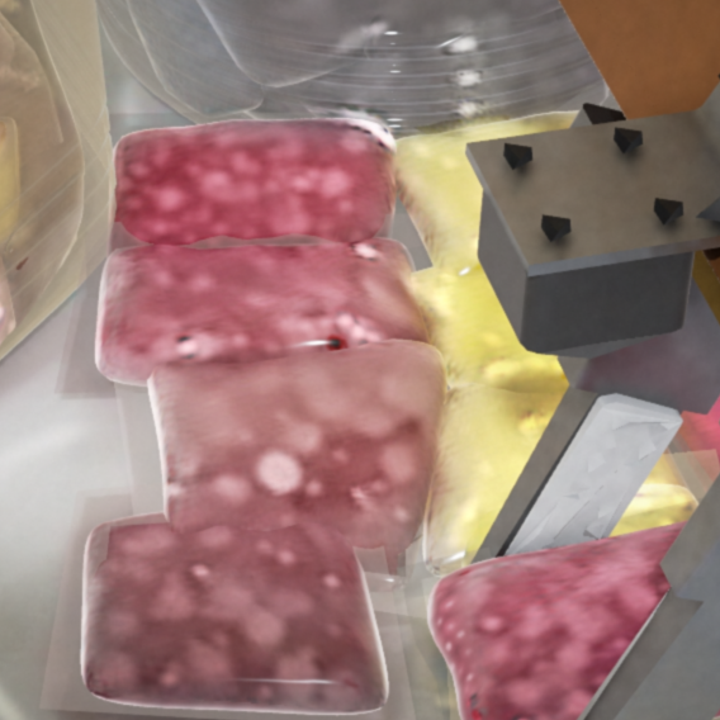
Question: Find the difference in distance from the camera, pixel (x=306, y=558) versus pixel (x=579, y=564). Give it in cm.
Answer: Just about 8.6 cm.

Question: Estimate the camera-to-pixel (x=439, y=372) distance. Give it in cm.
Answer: 64.7 cm, roughly.

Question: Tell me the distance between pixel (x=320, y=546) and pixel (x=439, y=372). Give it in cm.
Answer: Close to 4.5 cm.

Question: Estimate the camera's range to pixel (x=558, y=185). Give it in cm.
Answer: Roughly 47.2 cm from the viewpoint.

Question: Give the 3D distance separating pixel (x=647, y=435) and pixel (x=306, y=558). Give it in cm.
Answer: Somewhere around 10.7 cm.

